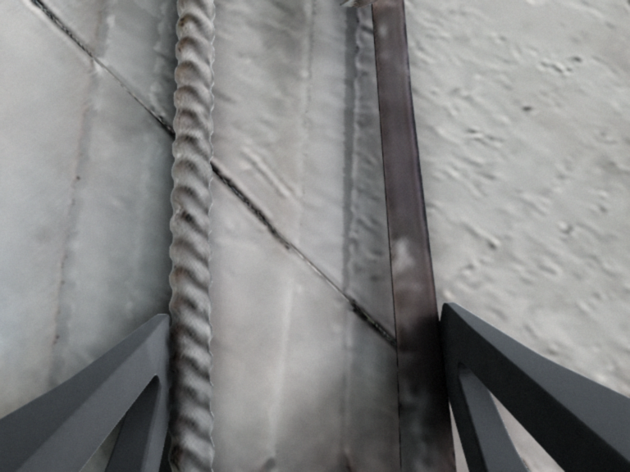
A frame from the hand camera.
The camera is separated from pixel [406, 117] by 5 in.
From the viewpoint of this photo, pixel [603, 301] is 5 in away.
From the camera's viewpoint, the farther of pixel [540, 179] and pixel [539, 421] is pixel [540, 179].
The direct distance between pixel [406, 117] and pixel [287, 294] works out to 2 in.
Pixel [427, 373] sits 4 in from the camera.
Pixel [539, 336] has a depth from the camera of 5 in.
